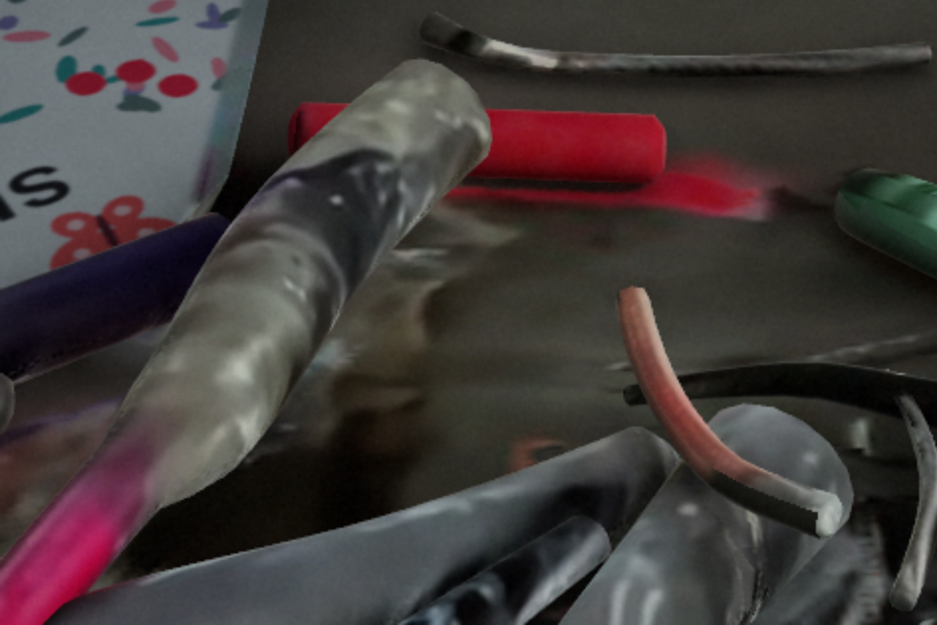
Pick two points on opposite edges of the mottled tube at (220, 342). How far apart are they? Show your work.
True size ~ 3.7 cm
Edge pixels: (178, 308), (289, 398)
Size in pixels = sqrt((289 - 178)**2 + (398 - 308)**2) = 143 px
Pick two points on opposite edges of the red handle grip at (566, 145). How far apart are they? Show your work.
True size ~ 2.0 cm
Edge pixels: (566, 180), (568, 111)
Size in pixels = sqrt((568 - 566)**2 + (180 - 111)**2) = 69 px
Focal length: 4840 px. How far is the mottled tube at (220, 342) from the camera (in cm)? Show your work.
Depth = focal length * true size / size in pixels = 4840 * 3.7 / 143 = 125.2 cm
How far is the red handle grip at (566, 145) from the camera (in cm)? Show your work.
Depth = focal length * true size / size in pixels = 4840 * 2.0 / 69 = 140.3 cm
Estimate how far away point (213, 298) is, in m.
1.236
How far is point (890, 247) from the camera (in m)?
1.345
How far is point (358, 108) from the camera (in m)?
1.308
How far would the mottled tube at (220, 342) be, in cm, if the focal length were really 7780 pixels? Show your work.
Depth = focal length * true size / size in pixels = 7780 * 3.7 / 143 = 201.3 cm
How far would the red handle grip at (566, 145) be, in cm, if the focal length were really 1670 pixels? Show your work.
Depth = focal length * true size / size in pixels = 1670 * 2.0 / 69 = 48.4 cm
